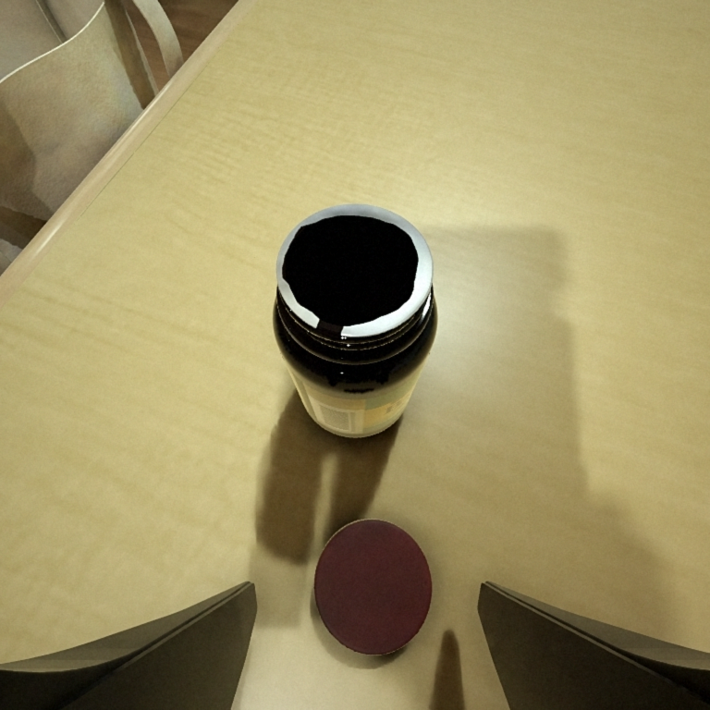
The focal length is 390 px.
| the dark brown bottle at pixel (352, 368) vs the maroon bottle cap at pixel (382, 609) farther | the maroon bottle cap |
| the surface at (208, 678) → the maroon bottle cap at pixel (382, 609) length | 6.3 cm |
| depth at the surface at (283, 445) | 16.1 cm |
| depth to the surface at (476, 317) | 18.4 cm |
